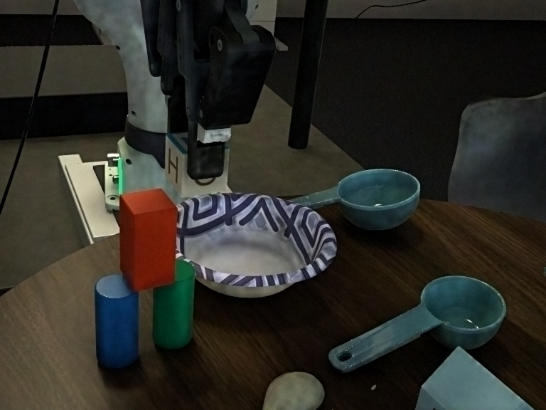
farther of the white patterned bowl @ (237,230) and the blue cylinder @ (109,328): the white patterned bowl
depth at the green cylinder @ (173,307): 47.8 cm
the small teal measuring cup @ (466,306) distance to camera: 55.5 cm
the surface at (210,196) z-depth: 62.6 cm
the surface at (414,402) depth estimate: 47.4 cm
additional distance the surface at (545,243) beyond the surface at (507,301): 9.8 cm
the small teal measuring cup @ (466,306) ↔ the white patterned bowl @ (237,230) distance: 21.5 cm
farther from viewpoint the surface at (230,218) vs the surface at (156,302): the surface at (230,218)
